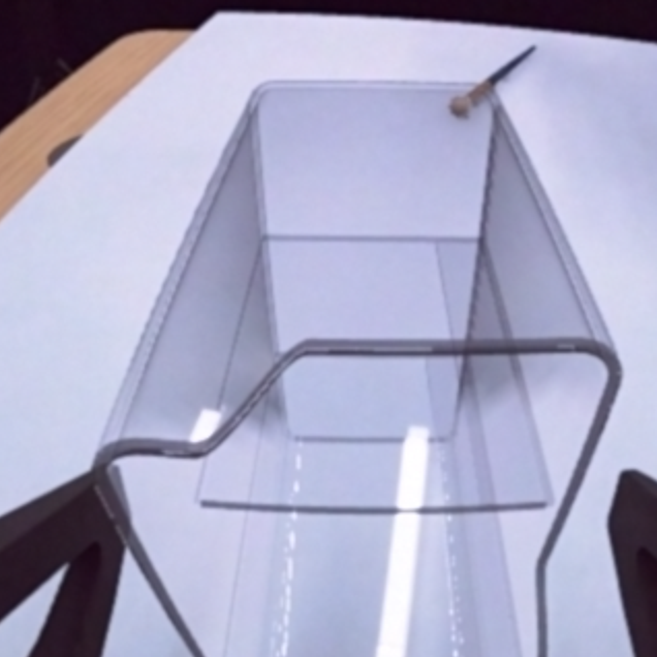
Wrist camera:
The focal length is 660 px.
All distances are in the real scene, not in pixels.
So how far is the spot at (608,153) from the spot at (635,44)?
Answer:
235 millimeters
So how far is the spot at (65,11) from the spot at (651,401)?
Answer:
1759 millimeters
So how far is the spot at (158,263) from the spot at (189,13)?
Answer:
1356 millimeters
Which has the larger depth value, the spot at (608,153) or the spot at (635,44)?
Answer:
The spot at (635,44)
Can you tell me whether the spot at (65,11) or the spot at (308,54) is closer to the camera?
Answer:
The spot at (308,54)
